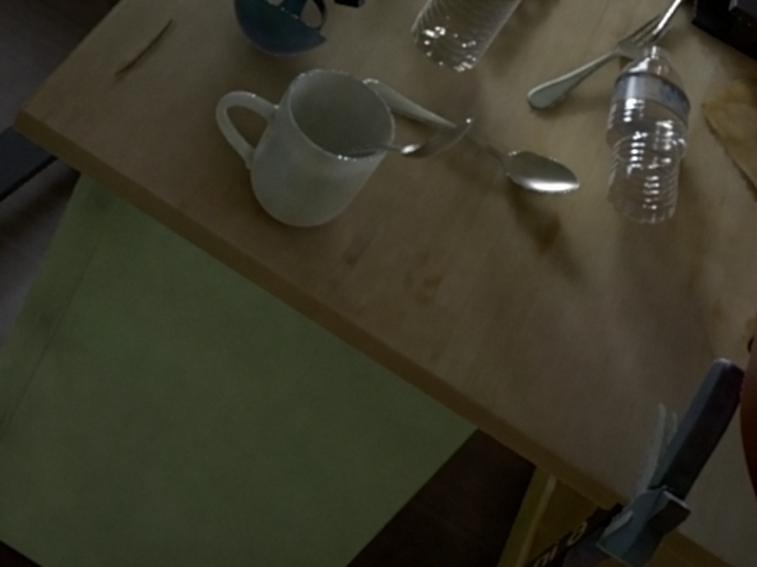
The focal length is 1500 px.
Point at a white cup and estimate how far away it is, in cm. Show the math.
Position in the image: (285, 173)
Endpoints: (251, 171), (383, 101)
Span in pixels = sqrt((383 - 251)^2 + (171 - 101)^2) = 149 px
Actual span: about 10.8 cm
Distance = focal length * actual span / span in pixels = 1500 * 10.8 / 149 = 108.7 cm
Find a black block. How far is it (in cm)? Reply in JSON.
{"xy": [749, 11], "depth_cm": 145.6}
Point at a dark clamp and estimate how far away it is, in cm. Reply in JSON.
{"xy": [697, 444], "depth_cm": 103.5}
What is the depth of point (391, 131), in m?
1.070
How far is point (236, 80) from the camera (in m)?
1.173
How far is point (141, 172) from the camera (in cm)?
107.8
